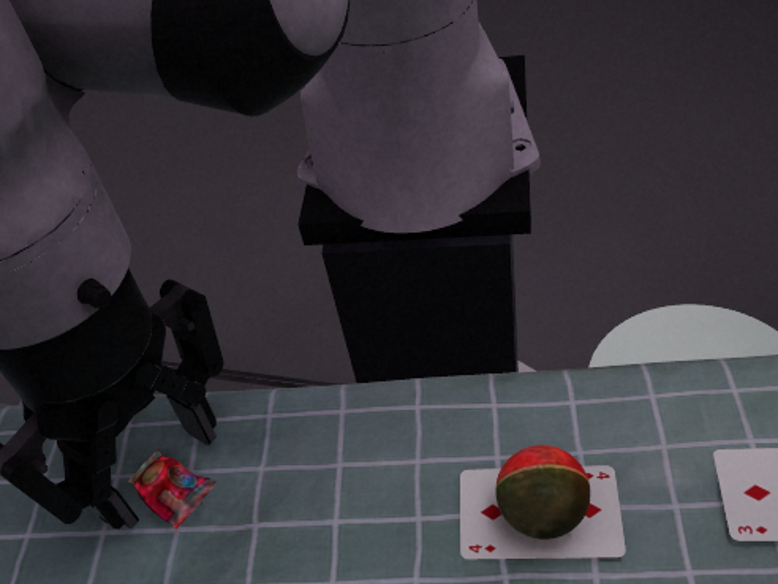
Edge to edge, the red candy packet at column 174, row 489 spans 31 millimetres.
Seen from the camera, the red candy packet at column 174, row 489 lies at a depth of 517 millimetres.
